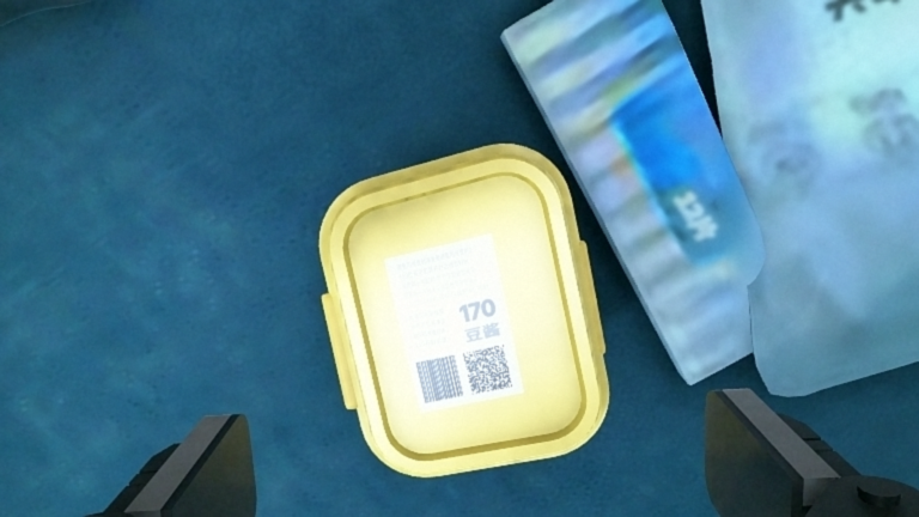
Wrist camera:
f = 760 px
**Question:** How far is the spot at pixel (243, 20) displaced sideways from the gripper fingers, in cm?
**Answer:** Left 7.9 cm

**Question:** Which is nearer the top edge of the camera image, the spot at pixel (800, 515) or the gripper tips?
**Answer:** The gripper tips

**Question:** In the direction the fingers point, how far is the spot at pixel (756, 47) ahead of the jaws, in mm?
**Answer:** About 125 mm

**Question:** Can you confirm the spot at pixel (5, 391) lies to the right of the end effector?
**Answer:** Nope

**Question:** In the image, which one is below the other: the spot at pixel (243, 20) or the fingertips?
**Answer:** The fingertips

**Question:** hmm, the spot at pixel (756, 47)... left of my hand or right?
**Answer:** Right

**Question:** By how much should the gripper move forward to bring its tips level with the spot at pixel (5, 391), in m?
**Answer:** About 0.134 m

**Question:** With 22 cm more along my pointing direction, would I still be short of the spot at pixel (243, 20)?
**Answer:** Nope

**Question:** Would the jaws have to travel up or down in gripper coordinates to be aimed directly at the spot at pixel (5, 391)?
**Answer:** Down

